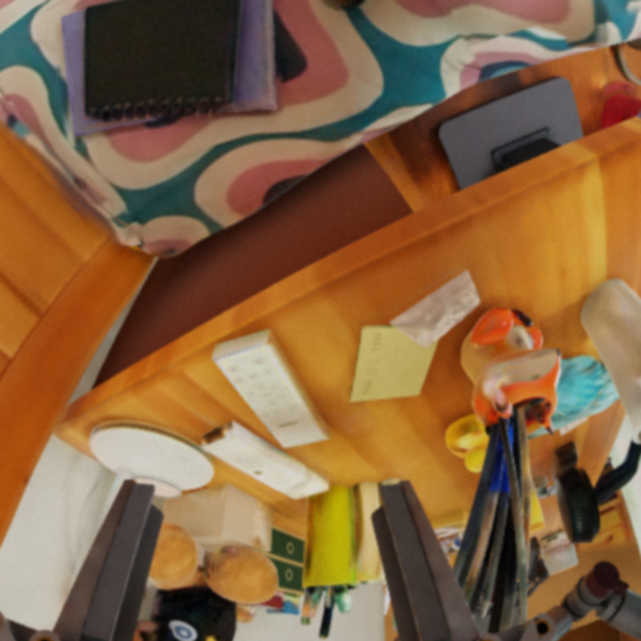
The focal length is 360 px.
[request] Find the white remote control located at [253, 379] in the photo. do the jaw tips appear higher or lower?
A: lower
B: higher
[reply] A
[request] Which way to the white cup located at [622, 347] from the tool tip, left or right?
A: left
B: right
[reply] B
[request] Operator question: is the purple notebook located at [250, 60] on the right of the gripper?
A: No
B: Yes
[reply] A
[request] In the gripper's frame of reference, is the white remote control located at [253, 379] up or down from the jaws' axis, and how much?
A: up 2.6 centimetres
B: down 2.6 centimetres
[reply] B
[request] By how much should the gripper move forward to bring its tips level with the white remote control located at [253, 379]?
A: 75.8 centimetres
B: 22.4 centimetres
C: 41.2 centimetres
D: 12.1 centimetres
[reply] D
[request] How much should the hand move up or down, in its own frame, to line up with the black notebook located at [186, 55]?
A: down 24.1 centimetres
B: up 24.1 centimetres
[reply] B
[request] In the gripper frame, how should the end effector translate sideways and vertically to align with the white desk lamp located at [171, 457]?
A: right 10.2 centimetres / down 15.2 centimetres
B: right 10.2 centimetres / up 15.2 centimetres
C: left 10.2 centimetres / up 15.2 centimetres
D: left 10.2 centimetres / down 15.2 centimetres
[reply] D
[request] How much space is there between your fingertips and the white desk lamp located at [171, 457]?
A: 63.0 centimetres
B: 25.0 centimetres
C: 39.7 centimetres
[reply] B
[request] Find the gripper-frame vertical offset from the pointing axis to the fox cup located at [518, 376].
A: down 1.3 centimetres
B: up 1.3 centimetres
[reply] B
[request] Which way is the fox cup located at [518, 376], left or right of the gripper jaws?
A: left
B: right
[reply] B
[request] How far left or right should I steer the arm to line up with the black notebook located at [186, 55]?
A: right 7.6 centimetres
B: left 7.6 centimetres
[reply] B
